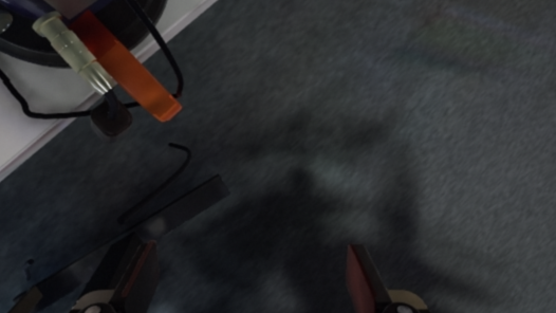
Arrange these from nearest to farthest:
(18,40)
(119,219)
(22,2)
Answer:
(22,2) → (18,40) → (119,219)

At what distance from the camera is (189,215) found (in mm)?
1027

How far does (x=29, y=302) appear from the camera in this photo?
0.39 m

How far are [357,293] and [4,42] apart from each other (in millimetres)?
272

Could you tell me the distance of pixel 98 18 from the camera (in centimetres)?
23.1

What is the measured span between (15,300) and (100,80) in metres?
1.06

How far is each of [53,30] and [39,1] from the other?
0.061 feet

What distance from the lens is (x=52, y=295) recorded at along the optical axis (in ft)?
3.13

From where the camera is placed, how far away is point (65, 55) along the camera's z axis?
0.20 metres

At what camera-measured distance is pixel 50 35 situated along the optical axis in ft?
0.62

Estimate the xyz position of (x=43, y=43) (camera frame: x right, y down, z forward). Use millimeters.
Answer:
(-162, -78, 224)

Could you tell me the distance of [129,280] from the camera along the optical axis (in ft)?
0.41

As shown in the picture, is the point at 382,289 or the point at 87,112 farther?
the point at 87,112

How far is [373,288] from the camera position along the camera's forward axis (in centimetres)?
12.7

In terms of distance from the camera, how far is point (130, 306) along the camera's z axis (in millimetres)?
122

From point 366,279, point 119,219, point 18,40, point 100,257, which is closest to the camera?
point 366,279

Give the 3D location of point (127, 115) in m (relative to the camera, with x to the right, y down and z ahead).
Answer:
(-0.105, -0.028, 0.230)

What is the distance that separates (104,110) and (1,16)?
0.08m

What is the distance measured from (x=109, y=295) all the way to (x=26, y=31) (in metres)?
0.20

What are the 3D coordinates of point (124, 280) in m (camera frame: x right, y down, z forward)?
(-0.058, 0.047, 0.126)

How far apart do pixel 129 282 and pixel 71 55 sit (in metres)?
0.14

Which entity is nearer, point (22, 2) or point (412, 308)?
point (412, 308)

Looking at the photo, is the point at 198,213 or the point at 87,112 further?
the point at 198,213
